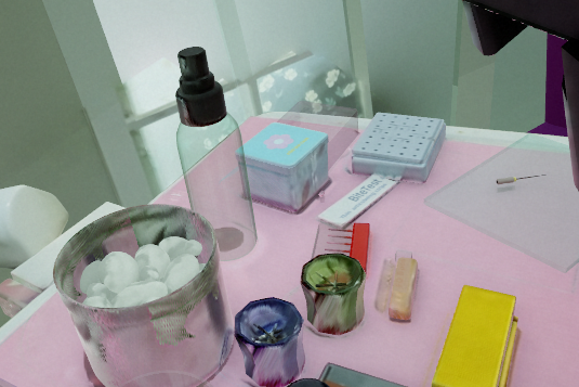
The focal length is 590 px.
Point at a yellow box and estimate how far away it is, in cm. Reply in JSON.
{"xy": [483, 310], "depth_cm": 25.5}
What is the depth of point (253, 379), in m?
0.268
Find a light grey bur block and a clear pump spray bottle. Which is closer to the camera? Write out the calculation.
Light grey bur block: pixel (422, 138), depth ≈ 39.9 cm
Clear pump spray bottle: pixel (233, 217), depth ≈ 32.7 cm
Compare the depths: 32.7 < 39.9
Answer: clear pump spray bottle
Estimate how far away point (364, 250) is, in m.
0.325
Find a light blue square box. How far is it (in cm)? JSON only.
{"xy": [280, 153], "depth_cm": 37.1}
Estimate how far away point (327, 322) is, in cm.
28.2
